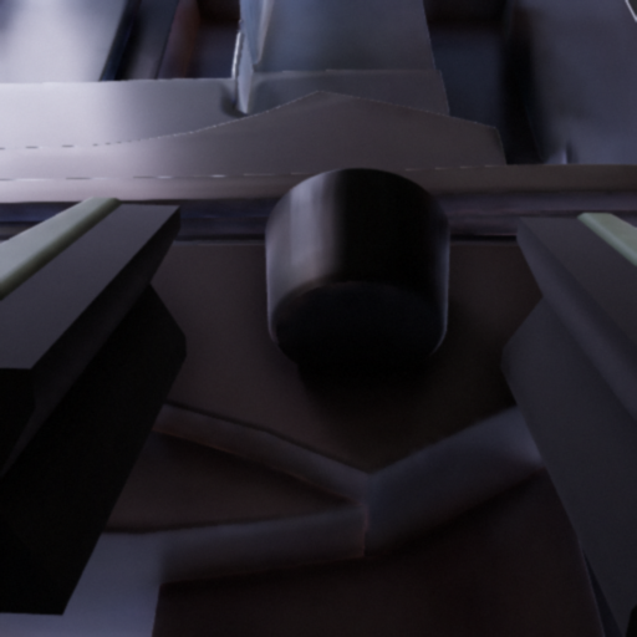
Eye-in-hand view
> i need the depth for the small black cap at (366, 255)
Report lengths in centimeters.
9.8 cm
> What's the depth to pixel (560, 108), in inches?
9.6 in
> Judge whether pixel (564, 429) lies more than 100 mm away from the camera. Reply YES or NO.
NO
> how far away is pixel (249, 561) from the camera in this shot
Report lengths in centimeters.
11.8 cm
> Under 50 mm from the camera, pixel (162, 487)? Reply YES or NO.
NO
